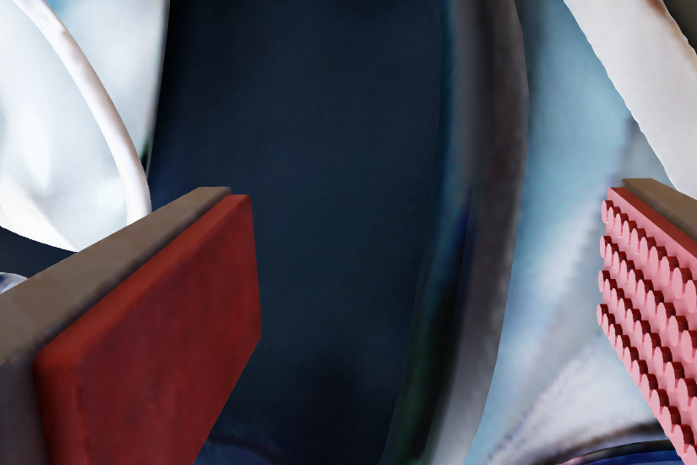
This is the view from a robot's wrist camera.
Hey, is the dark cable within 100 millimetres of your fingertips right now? Yes.
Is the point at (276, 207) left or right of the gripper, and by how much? Left by 32 millimetres.
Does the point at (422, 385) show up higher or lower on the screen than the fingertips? Lower.
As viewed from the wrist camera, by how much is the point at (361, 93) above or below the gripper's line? Up by 21 millimetres.
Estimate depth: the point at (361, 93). About 149 millimetres.
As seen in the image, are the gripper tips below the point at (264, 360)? No.
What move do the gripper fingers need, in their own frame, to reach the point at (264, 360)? Left by 36 millimetres; down by 37 millimetres; forward by 47 millimetres.
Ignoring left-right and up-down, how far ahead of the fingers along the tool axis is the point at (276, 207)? About 51 millimetres.
